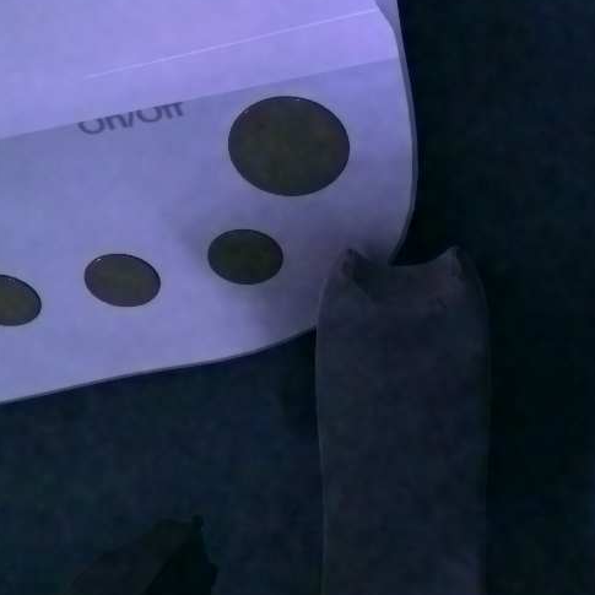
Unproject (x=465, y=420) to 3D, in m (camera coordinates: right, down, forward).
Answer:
(0.019, 0.014, 0.117)

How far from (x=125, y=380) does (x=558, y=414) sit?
0.224ft

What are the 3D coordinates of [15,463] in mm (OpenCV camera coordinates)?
(-46, 27, 176)

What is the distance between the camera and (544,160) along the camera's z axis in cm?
14.3

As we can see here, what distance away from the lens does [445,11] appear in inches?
5.29

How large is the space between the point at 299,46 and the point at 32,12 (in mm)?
25

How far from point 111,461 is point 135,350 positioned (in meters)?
0.04

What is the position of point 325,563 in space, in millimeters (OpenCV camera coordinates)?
(4, 35, 136)

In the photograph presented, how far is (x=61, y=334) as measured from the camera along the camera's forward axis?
0.13 metres

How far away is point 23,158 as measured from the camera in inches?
4.47

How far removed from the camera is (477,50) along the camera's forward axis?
0.447 feet

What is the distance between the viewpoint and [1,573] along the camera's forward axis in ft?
0.62

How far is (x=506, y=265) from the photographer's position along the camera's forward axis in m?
0.15

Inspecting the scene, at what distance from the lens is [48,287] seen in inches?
5.01

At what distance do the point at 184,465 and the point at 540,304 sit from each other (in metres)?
0.06

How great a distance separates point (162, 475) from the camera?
17.5 centimetres
